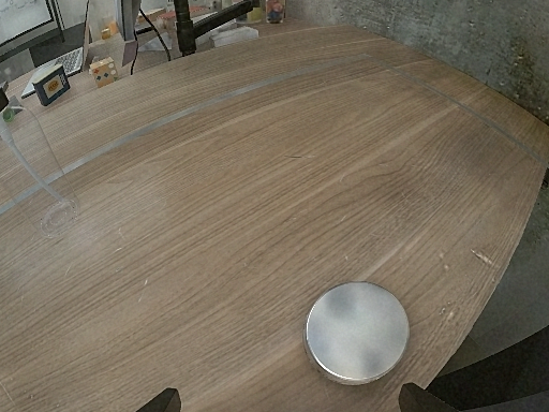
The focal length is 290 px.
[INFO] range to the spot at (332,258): 26.0 cm
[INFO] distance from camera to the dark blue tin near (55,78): 57.2 cm
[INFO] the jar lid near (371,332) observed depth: 19.8 cm
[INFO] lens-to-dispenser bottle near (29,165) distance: 20.4 cm
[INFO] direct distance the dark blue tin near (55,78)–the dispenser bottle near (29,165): 59.6 cm
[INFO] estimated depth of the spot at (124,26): 47.9 cm
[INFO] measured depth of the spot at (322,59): 57.4 cm
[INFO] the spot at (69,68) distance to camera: 72.9 cm
